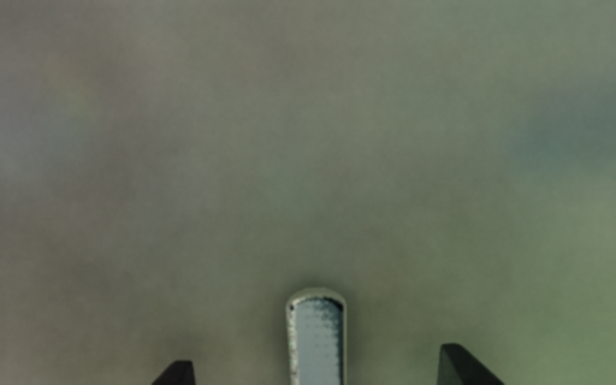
How far must the arm move sideways so the gripper is aligned with the spot at (343, 248)?
=> Right 4 millimeters
I want to know the distance between the gripper fingertips and the spot at (604, 264).
=> About 50 millimeters
camera to the spot at (193, 309) distance pls
=> About 114 millimeters
How much do the fingers need to go left or right to get in line with the spot at (193, 309)?
=> Left 20 millimeters
